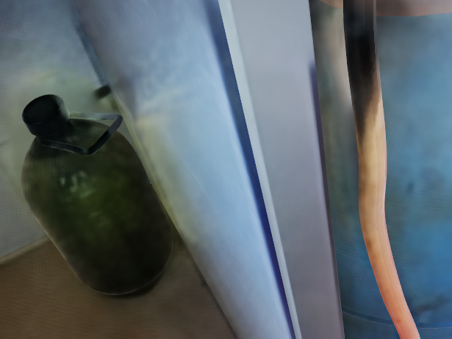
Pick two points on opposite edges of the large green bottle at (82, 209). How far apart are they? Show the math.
Physical size ≈ 14.8 cm
Edges: (42, 227), (149, 180)
Size in pixels = √((149 − 42)² + (227 − 180)²) = 117 px
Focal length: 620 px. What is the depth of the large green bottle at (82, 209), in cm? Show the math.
Distance = focal length × physical size ÷ size in pixels = 620 × 14.8 ÷ 117 = 78.4 cm
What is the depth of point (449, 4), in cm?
35.8
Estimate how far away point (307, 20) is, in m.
0.187
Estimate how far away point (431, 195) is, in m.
0.396
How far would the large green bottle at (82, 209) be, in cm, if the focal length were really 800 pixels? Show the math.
Distance = focal length × physical size ÷ size in pixels = 800 × 14.8 ÷ 117 = 101.2 cm
